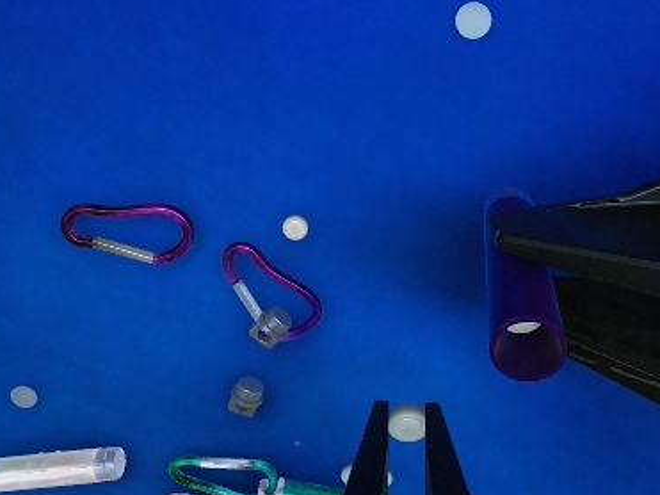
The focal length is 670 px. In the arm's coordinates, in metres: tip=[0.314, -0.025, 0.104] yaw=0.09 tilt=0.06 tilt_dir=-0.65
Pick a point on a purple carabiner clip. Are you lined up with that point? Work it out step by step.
Purple carabiner clip: at (70, 232)
Where the gripper would land: (394, 246)
Gap right in the picture: about -0.117 m
Gap up in the picture: about 0.011 m
Picture right, in the arm's axes = (cos(yaw), sin(yaw)) = (cos(0.09), sin(0.09)) = (0.996, 0.090)
Picture up, in the arm's axes = (-sin(yaw), cos(yaw)) = (-0.090, 0.996)
Move = gap right * picture right + gap up * picture up = -0.117 * (0.996, 0.090) + 0.011 * (-0.090, 0.996) = (-0.118, 0.000) m
New position = tip + move = (0.314, -0.025) + (-0.118, 0.000) = (0.196, -0.025) m
Length of the move = sqrt((-0.118)^2 + 0.000^2) = 0.118 m
Lined up (within 0.02 m)? 0.118 >= 0.02, so no
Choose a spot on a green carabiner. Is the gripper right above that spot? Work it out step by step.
Green carabiner: at (175, 465)
Where the gripper would land: (394, 246)
Gap right in the picture: about -0.091 m
Gap up in the picture: about -0.095 m
Picture right, in the arm's axes = (cos(yaw), sin(yaw)) = (cos(0.09), sin(0.09)) = (0.996, 0.090)
Picture up, in the arm's axes = (-sin(yaw), cos(yaw)) = (-0.090, 0.996)
Move = gap right * picture right + gap up * picture up = -0.091 * (0.996, 0.090) + (-0.095) * (-0.090, 0.996) = (-0.082, -0.103) m
New position = tip + move = (0.314, -0.025) + (-0.082, -0.103) = (0.232, -0.128) m
Length of the move = sqrt((-0.082)^2 + (-0.103)^2) = 0.132 m
Lined up (within 0.02 m)? 0.132 >= 0.02, so no
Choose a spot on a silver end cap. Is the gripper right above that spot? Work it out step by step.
Silver end cap: at (249, 392)
Where the gripper would land: (394, 246)
Gap right in the picture: about -0.056 m
Gap up in the picture: about -0.055 m
Picture right, in the arm's axes = (cos(yaw), sin(yaw)) = (cos(0.09), sin(0.09)) = (0.996, 0.090)
Picture up, in the arm's axes = (-sin(yaw), cos(yaw)) = (-0.090, 0.996)
Move = gap right * picture right + gap up * picture up = -0.056 * (0.996, 0.090) + (-0.055) * (-0.090, 0.996) = (-0.051, -0.060) m
New position = tip + move = (0.314, -0.025) + (-0.051, -0.060) = (0.263, -0.085) m
Length of the move = sqrt((-0.051)^2 + (-0.060)^2) = 0.079 m
Lined up (within 0.02 m)? 0.079 >= 0.02, so no
